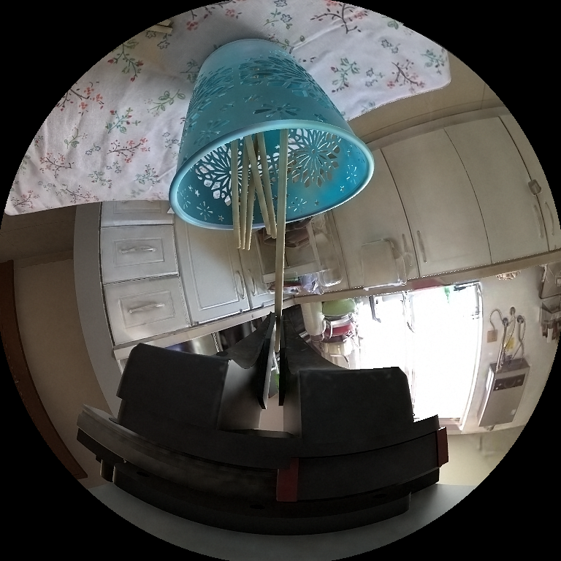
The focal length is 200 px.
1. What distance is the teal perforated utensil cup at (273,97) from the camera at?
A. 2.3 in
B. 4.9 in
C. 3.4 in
A. 2.3 in
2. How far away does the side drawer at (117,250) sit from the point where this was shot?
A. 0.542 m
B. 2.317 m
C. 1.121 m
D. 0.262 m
A. 0.542 m
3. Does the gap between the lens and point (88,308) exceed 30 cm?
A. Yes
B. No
A. Yes
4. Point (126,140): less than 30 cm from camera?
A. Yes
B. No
A. Yes
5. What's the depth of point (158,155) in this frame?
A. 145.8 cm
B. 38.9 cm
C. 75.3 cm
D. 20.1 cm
D. 20.1 cm
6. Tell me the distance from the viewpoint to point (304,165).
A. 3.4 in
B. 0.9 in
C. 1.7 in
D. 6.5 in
D. 6.5 in
